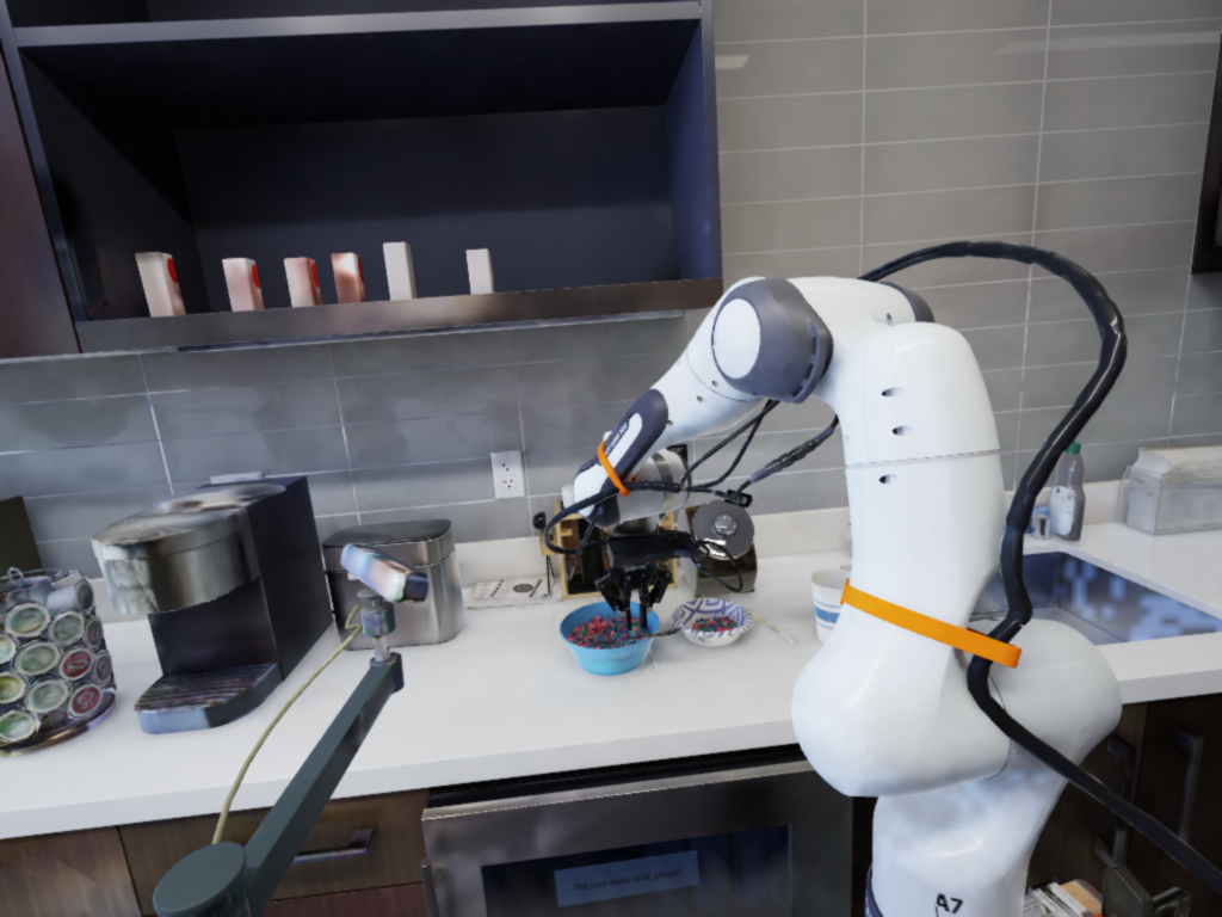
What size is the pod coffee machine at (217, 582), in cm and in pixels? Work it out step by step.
Real size ≈ 40.0 cm
Edges: (194, 489), (249, 713)
Size in pixels = sqrt((249 - 194)^2 + (713 - 489)^2) = 231 px
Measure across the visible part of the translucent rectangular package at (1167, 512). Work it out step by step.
Real size ≈ 15.1 cm
Edges: (1167, 534), (1169, 472)
Size in pixels = sqrt((1169 - 1167)^2 + (534 - 472)^2) = 62 px
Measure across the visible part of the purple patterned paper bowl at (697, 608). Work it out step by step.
Real size ≈ 14.7 cm
Edges: (672, 622), (753, 622)
Size in pixels = 753 - 672 = 81 px
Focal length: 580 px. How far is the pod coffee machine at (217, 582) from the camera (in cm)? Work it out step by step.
Depth = focal length * real size / size in pixels = 580 * 40.0 / 231 = 100.4 cm
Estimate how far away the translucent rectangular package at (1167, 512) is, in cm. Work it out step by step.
Depth = focal length * real size / size in pixels = 580 * 15.1 / 62 = 141.3 cm
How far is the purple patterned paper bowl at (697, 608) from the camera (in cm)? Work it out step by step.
Depth = focal length * real size / size in pixels = 580 * 14.7 / 81 = 105.3 cm
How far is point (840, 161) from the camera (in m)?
1.266
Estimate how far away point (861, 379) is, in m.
0.454
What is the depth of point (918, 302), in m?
0.535
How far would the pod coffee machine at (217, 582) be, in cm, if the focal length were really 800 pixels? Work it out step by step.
Depth = focal length * real size / size in pixels = 800 * 40.0 / 231 = 138.5 cm
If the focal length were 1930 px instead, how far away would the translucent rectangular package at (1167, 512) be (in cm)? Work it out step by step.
Depth = focal length * real size / size in pixels = 1930 * 15.1 / 62 = 470.0 cm
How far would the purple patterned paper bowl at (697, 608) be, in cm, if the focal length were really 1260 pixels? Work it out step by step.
Depth = focal length * real size / size in pixels = 1260 * 14.7 / 81 = 228.7 cm
